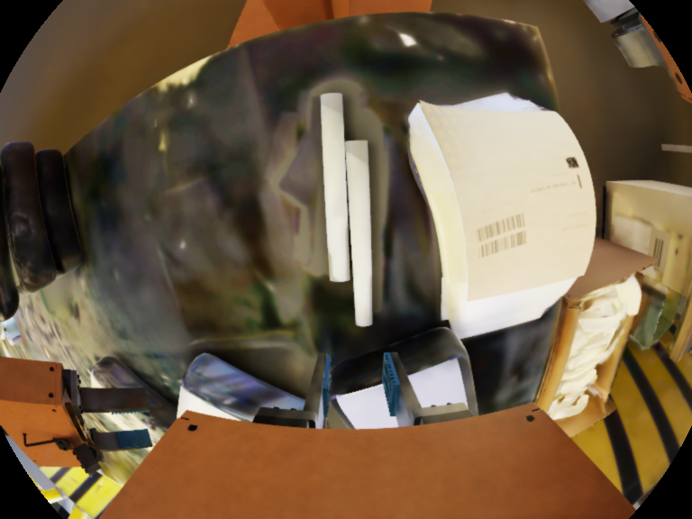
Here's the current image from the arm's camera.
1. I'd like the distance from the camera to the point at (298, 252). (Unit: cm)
I'd estimate 21.9cm.
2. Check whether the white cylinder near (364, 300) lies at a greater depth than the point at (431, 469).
yep
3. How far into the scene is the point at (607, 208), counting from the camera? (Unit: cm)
About 81.9cm.
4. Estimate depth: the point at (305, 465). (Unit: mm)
Estimated at 68mm.
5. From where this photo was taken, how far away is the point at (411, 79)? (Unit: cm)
Roughly 17.3cm from the viewpoint.
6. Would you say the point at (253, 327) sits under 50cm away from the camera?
yep
